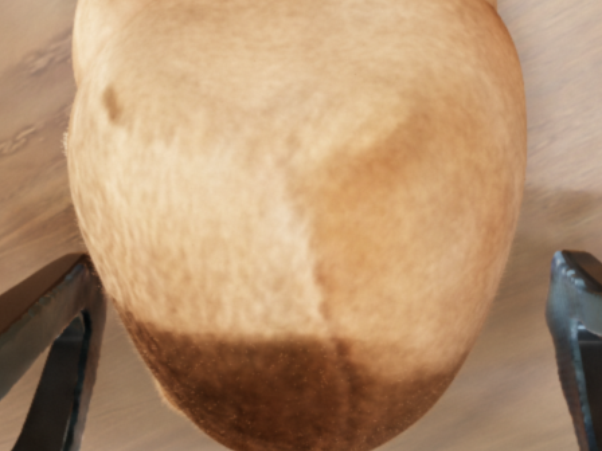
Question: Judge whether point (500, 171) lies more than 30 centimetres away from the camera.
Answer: no

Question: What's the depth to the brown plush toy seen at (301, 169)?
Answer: 11.4 centimetres

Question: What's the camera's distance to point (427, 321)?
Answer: 12.4 centimetres

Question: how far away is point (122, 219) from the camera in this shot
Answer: 12.1 centimetres

